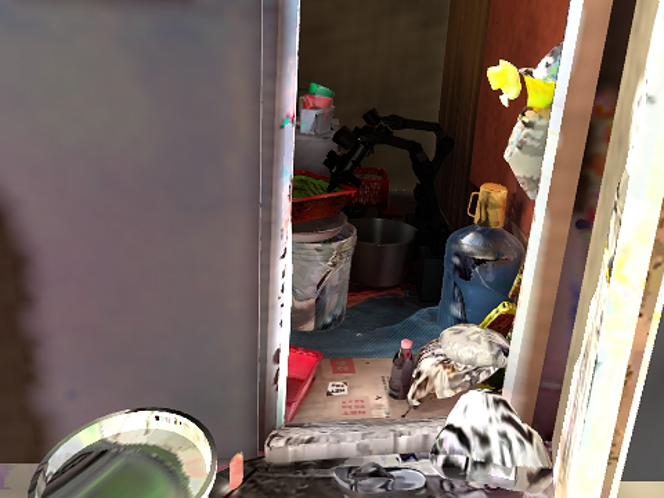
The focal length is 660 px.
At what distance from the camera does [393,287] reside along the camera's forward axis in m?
2.709

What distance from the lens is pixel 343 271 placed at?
7.493 ft

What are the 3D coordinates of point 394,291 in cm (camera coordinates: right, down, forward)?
(25.5, 17.1, 267.0)

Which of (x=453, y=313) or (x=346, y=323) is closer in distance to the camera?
(x=453, y=313)

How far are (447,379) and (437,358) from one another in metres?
0.086

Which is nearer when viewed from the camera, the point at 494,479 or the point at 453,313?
the point at 494,479

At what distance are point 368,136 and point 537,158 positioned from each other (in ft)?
2.582

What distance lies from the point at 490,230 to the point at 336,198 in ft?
1.732

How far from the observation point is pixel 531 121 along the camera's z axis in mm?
1605

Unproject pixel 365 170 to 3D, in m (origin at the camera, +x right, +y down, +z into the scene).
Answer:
(0.171, -0.394, 3.332)

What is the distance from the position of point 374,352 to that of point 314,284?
30.2 cm

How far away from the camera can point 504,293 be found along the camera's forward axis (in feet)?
7.182

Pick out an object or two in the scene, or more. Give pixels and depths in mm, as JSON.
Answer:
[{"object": "plastic mug", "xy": [490, 197], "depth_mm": 2147}, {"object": "plastic container", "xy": [310, 125], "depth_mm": 2414}, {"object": "red plastic basket", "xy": [329, 208], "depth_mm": 2246}, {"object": "striped cloth bag", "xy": [468, 447], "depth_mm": 1497}]

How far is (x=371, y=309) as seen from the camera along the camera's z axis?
2516 millimetres

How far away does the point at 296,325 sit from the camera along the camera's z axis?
2.313 meters

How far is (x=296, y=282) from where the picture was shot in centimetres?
224.8

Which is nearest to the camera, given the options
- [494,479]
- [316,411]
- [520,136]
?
[494,479]

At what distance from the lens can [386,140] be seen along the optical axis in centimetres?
232.3
